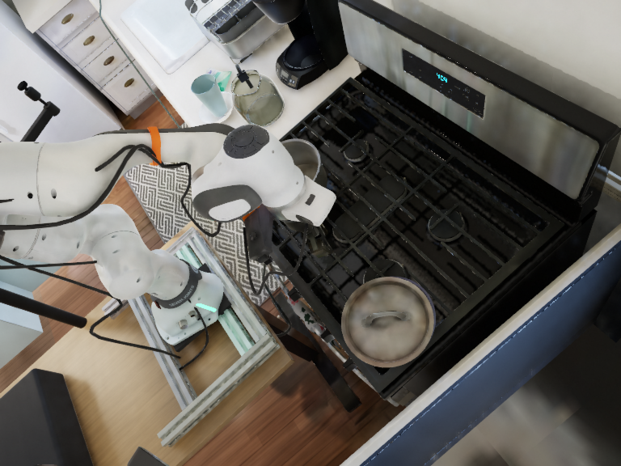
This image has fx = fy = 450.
Input: whats closer to the camera pixel column 93, row 239 or the cutlery caddy @ column 236, row 23
Output: pixel column 93, row 239
Input: Depth reading at the beige pot lid @ column 399, row 323? Report lengths in cm.
Output: 92cm
Input: Which sits closer to the camera, pixel column 376, row 336 or the glass coffee carafe @ column 251, row 91, in this frame?
Output: pixel column 376, row 336
Input: Say the depth of the stove grate @ column 321, row 309. Report lengths in cm.
Output: 108cm
Input: Tell me how much more distant the light teal cup @ column 200, row 86 is than pixel column 481, row 309. Report lengths in cm.
Output: 53cm
